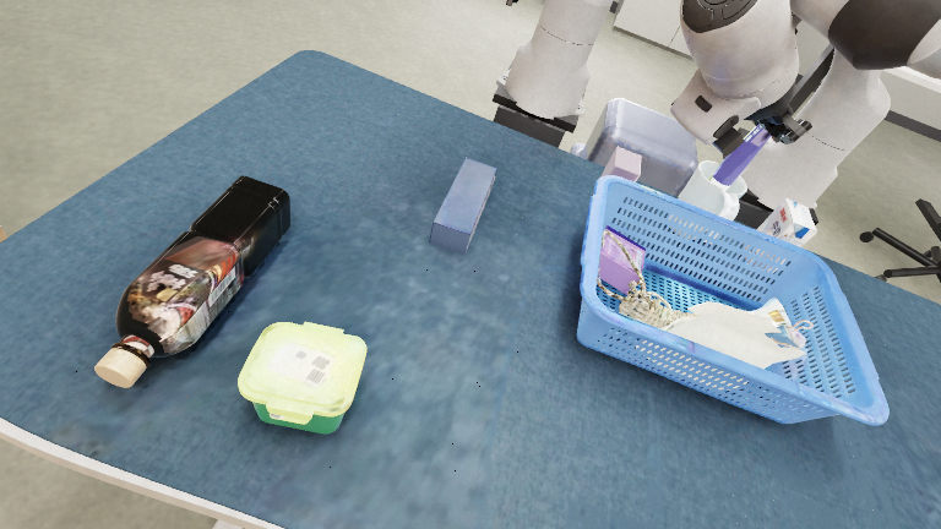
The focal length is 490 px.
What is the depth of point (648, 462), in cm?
51.5
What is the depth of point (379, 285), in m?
0.578
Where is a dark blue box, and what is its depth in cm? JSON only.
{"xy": [463, 221], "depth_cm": 63.4}
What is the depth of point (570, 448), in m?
0.502
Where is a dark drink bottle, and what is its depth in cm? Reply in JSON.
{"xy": [188, 295], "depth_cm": 43.8}
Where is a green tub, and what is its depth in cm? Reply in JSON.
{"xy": [299, 375], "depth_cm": 40.5}
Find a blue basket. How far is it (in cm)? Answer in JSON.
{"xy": [612, 194], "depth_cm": 68.2}
